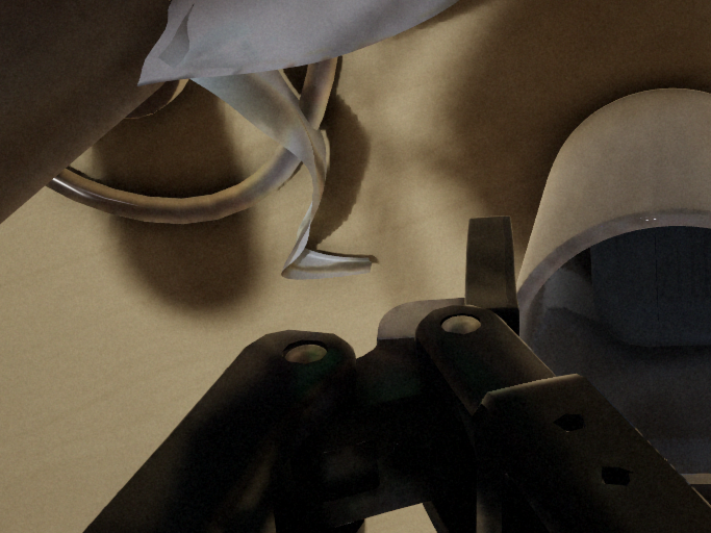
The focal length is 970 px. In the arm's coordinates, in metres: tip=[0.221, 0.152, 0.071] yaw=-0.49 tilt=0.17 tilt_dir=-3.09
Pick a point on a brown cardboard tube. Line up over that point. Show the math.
Brown cardboard tube: pixel (45, 77)
Spot straight below the gripper: (656, 60)
Error right in the picture ≈ -0.133 m
Error up in the picture ≈ 0.016 m
Picture right, in the arm's axes = (cos(yaw), sin(yaw)) = (cos(-0.49), sin(-0.49)) = (0.882, -0.471)
Picture up, in the arm's axes = (-sin(yaw), cos(yaw)) = (0.471, 0.882)
Move = error right · picture right + error up · picture up = -0.133 · (0.882, -0.471) + 0.016 · (0.471, 0.882) = (-0.110, 0.077) m
Goal = tip + move = (0.221, 0.152) + (-0.110, 0.077) = (0.111, 0.229) m
Length of the move = √((-0.110)² + 0.077²) = 0.134 m
Lined up to begin with (within 0.02 m)? 0.134 ≥ 0.02, so no
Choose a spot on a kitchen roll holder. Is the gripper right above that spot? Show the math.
Kitchen roll holder: pixel (100, 198)
Spot straight below the gripper: (656, 60)
Error right in the picture ≈ -0.169 m
Error up in the picture ≈ -0.047 m
Picture right, in the arm's axes = (cos(yaw), sin(yaw)) = (cos(-0.49), sin(-0.49)) = (0.882, -0.471)
Picture up, in the arm's axes = (-sin(yaw), cos(yaw)) = (0.471, 0.882)
Move = error right · picture right + error up · picture up = -0.169 · (0.882, -0.471) + (-0.047) · (0.471, 0.882) = (-0.171, 0.038) m
Goal = tip + move = (0.221, 0.152) + (-0.171, 0.038) = (0.050, 0.190) m
Length of the move = √((-0.171)² + 0.038²) = 0.175 m
Lined up (within 0.02 m)? 0.175 ≥ 0.02, so no
